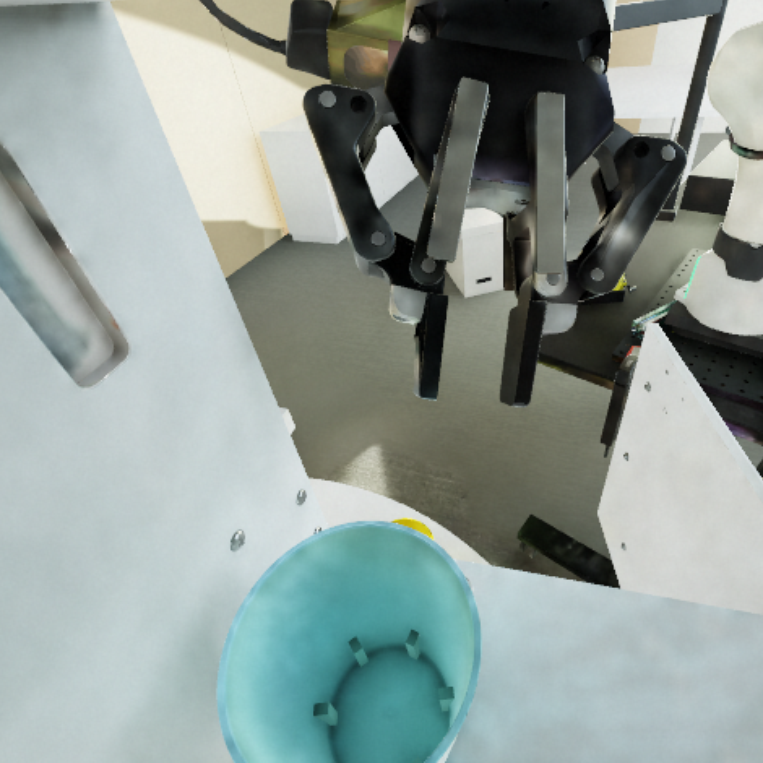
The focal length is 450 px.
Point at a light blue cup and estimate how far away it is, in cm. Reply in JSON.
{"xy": [341, 617], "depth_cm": 18.5}
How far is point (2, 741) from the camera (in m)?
0.10
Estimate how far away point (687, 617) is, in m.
0.21
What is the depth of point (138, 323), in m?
0.12
